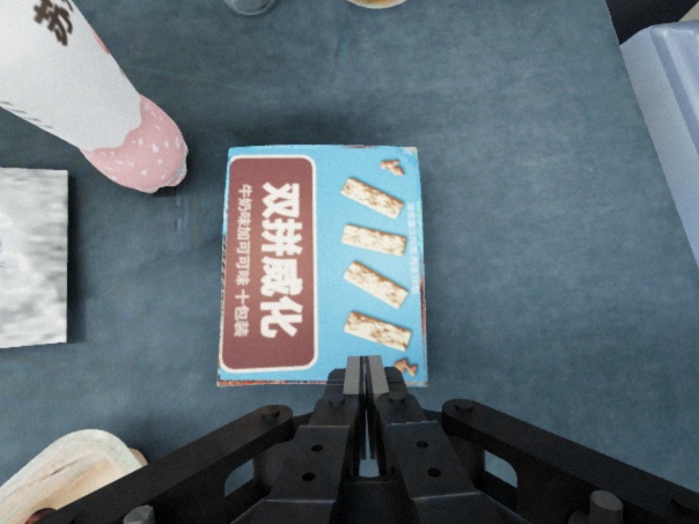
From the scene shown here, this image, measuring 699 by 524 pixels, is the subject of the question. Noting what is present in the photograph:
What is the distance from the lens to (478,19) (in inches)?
13.71

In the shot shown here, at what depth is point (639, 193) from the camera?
0.311 meters

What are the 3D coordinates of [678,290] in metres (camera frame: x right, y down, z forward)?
(0.262, 0.023, 0.294)

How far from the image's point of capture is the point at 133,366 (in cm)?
29.2

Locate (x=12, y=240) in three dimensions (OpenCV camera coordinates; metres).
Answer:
(-0.244, -0.016, 0.280)

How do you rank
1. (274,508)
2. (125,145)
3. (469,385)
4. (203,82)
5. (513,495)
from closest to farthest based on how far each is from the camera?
(274,508)
(513,495)
(125,145)
(469,385)
(203,82)

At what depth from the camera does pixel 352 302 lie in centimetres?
24.7

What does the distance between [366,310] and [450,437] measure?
0.149 metres

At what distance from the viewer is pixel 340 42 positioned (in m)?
0.346

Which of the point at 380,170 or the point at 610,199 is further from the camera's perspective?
the point at 610,199

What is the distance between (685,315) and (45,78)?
1.445 feet

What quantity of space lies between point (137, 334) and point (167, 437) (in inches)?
3.18

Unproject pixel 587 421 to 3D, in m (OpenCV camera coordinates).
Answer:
(0.178, 0.119, 0.276)

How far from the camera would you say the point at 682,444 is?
0.272 m

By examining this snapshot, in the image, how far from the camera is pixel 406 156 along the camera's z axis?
263mm

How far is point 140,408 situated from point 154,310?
0.240 ft

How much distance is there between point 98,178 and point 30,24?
0.581 ft

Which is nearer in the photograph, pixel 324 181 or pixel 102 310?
pixel 324 181

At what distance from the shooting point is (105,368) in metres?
0.292

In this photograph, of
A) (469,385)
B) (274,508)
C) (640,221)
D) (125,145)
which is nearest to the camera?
(274,508)

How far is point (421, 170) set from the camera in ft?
1.048

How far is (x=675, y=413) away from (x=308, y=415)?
311mm

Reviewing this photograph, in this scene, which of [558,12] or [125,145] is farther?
[558,12]
